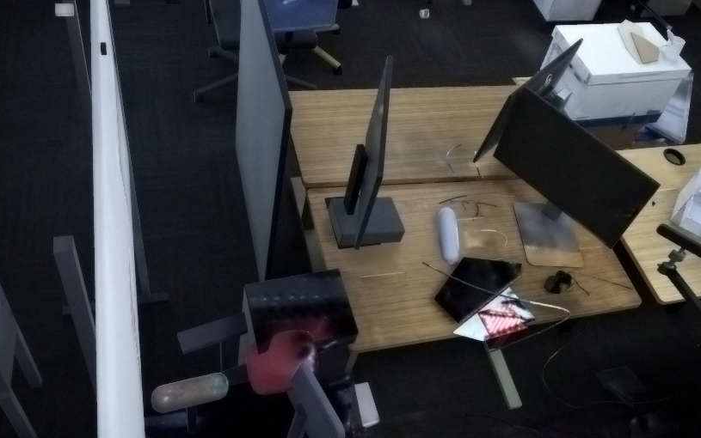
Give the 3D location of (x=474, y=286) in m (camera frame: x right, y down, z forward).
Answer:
(0.403, 0.220, 2.155)

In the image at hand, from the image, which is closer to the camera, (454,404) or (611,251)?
(611,251)

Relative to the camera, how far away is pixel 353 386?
2678mm

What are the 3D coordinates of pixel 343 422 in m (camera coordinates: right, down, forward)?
(-0.021, 0.634, 2.089)

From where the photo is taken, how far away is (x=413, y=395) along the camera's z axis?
2727 millimetres

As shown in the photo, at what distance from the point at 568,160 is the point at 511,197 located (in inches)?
15.03

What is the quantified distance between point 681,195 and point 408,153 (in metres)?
1.041

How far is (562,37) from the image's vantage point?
9.141 ft

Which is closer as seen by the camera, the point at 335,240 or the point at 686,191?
the point at 335,240

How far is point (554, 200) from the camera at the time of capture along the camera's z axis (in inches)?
89.87

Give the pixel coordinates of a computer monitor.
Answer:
(575, 179)

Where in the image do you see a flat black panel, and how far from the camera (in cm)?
(471,270), 221.3 cm

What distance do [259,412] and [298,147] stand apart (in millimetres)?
940

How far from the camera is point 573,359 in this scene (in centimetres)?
294.7

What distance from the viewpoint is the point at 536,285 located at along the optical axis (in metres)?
2.260

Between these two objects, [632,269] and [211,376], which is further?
[632,269]

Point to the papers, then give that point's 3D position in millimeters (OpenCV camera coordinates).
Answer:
[474, 323], at (396, 334, 2117)

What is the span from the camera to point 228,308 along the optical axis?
9.326ft

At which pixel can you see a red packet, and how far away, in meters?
(507, 321), 2.136 meters

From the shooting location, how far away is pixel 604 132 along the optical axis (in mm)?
2957

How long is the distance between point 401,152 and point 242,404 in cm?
106.8
